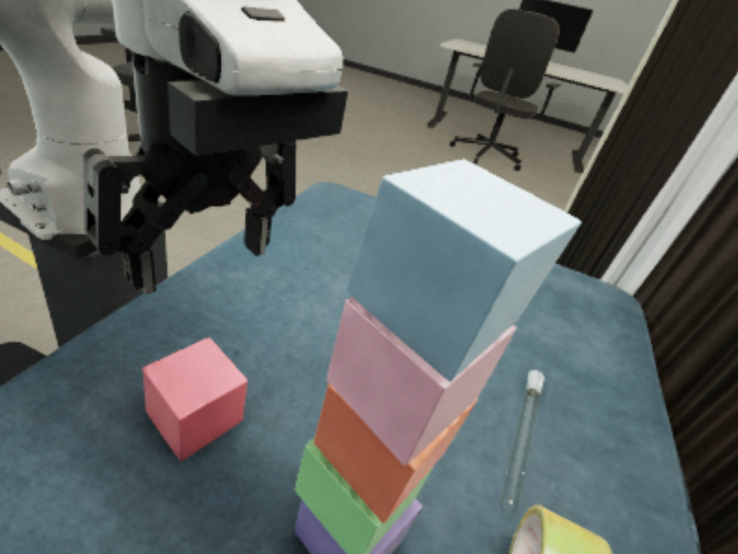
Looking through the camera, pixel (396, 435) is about 234 millimetres away.
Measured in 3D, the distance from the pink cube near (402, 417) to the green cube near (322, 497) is 137 millimetres.
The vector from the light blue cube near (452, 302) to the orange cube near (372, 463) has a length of 133 millimetres.
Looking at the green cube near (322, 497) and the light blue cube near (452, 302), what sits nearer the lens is the light blue cube.
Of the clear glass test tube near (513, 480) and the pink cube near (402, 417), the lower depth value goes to the pink cube.
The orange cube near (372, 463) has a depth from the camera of 264 millimetres.
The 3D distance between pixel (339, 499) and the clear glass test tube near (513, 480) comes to 239 millimetres.
